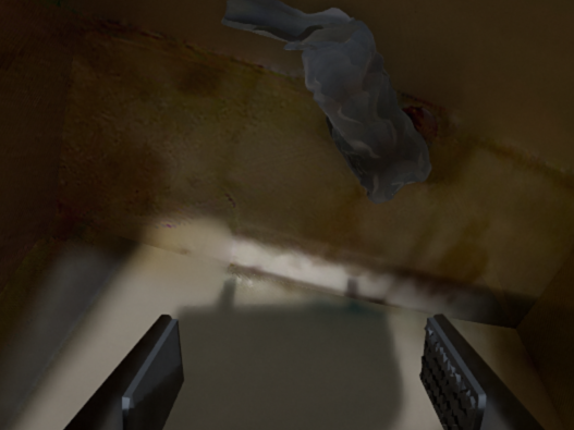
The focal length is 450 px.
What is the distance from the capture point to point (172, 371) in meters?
0.136

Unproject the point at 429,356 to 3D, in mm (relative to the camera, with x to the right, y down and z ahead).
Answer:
(45, 46, 136)

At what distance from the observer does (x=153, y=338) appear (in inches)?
5.08

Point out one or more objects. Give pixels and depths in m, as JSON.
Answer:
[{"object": "crumpled cloth", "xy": [345, 96], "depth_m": 0.229}]

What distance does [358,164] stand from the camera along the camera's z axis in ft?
0.853

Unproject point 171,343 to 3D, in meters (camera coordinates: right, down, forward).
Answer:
(-0.036, 0.041, 0.137)

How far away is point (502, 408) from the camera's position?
8.9 centimetres

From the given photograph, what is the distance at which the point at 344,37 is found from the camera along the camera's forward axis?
20.4 cm

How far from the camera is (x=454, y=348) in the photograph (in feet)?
0.396

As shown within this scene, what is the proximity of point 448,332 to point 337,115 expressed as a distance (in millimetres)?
140

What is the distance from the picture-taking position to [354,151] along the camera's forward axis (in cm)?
25.4

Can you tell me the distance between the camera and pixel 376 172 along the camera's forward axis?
25.2 cm
